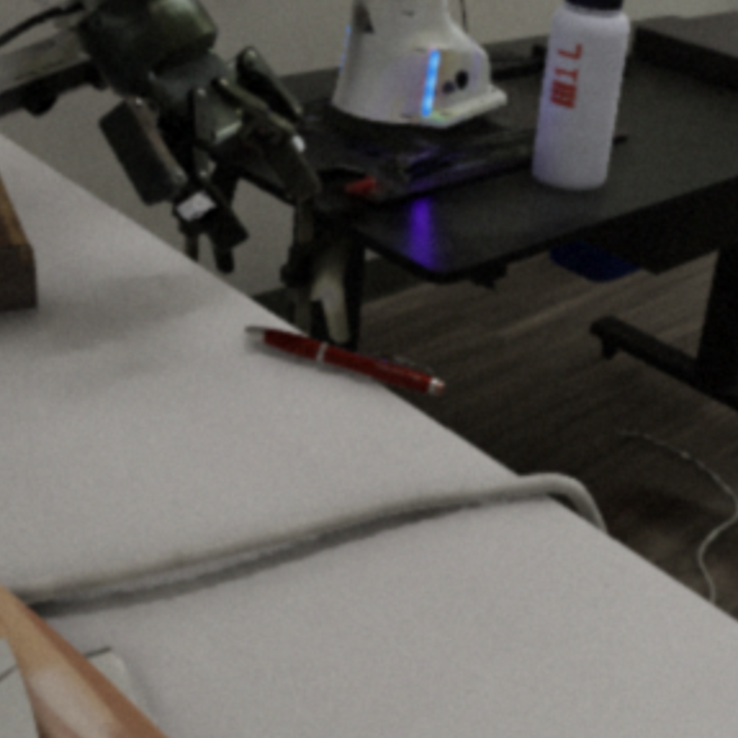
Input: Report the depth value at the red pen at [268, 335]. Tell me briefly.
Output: It's roughly 750 mm from the lens.
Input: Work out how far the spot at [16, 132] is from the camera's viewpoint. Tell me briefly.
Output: I'd say 1957 mm.
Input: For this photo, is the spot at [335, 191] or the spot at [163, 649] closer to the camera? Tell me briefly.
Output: The spot at [163, 649] is closer.
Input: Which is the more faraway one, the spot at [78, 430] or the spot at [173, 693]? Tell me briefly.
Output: The farther one is the spot at [78, 430].
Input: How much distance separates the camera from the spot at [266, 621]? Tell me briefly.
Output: Depth: 552 mm.
